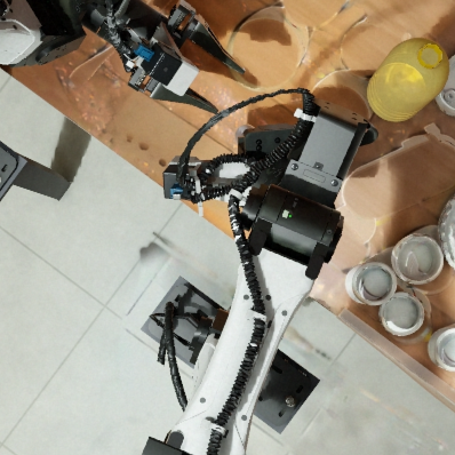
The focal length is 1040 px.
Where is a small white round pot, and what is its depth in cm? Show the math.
Position in the image: (415, 255)
Endpoints: (406, 236), (428, 282)
Span in pixels = √((428 - 406)² + (282 - 236)²) = 51 px
Physical span ≈ 5.9 cm
Depth = focal length · physical span / span in pixels = 1040 · 5.9 / 51 = 120.3 cm
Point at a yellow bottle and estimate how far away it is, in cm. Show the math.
Position in the image: (415, 79)
Endpoints: (385, 57), (430, 101)
Span in pixels = √((430 - 385)² + (101 - 57)²) = 63 px
Physical span ≈ 6.6 cm
Depth = focal length · physical span / span in pixels = 1040 · 6.6 / 63 = 109.0 cm
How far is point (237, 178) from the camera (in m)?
1.029
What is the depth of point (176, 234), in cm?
206.7
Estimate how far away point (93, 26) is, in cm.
109.4
